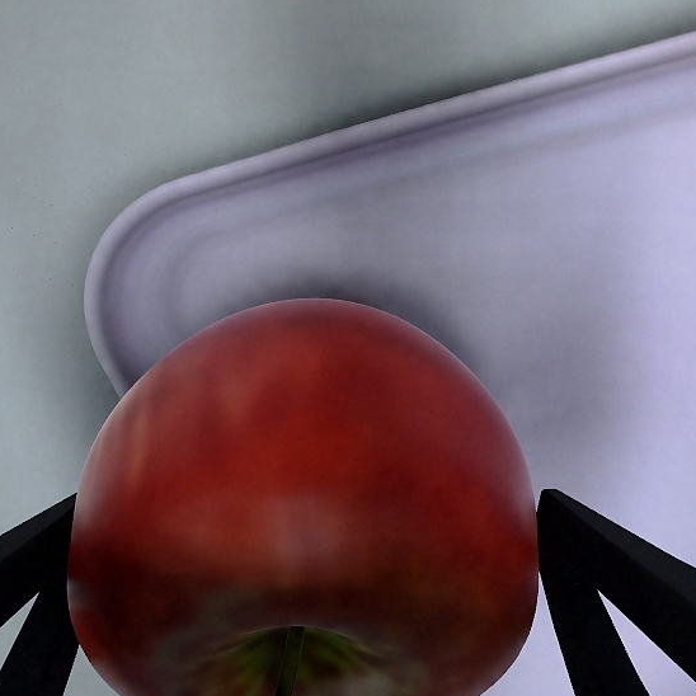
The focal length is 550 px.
Between the red apple at x=254, y=598 and the spot at x=466, y=605, how far is it?
=> 2.8 centimetres
Compute the depth of the spot at x=133, y=300 in camera coordinates.
=> 11.9 centimetres
Which one's further back, the spot at x=523, y=178 or the red apple at x=254, y=598?
=> The spot at x=523, y=178
